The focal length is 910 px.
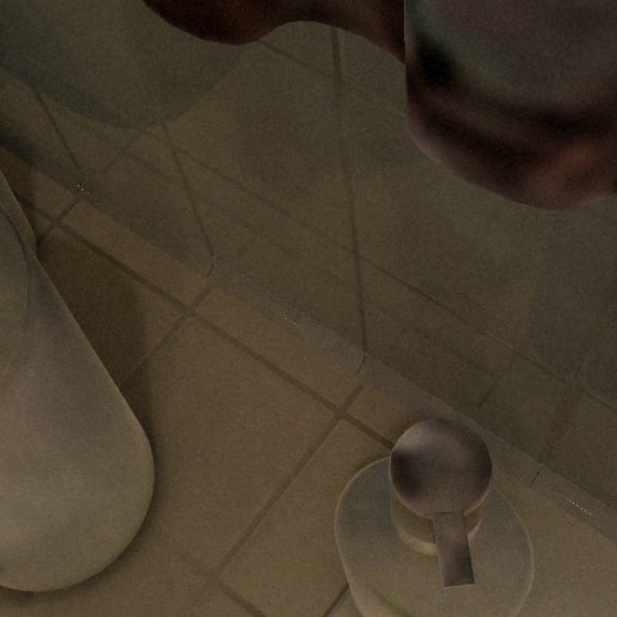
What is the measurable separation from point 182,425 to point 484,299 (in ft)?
0.688

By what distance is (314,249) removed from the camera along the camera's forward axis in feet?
1.433

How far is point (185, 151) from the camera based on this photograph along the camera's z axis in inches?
17.59

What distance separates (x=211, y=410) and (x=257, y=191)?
0.141m

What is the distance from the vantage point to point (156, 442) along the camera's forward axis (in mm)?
503

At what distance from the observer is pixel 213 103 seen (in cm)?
38.7

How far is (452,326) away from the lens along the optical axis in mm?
406

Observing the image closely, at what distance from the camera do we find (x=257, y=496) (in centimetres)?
48.3

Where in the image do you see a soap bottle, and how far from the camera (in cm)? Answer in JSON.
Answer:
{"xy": [445, 565], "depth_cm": 26.3}

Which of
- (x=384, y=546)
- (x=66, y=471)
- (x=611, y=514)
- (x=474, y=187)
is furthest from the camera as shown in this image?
(x=611, y=514)

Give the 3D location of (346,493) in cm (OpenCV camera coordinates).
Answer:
(1.5, 7.5, 36.7)

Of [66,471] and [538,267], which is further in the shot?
[66,471]

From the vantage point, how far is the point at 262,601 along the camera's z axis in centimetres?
45.6

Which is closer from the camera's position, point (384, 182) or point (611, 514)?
point (384, 182)

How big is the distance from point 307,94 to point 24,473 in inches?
6.92

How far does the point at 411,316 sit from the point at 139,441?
0.154m

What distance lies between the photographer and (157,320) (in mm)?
539

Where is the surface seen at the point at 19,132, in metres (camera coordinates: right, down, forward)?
(-0.188, -0.114, 0.598)
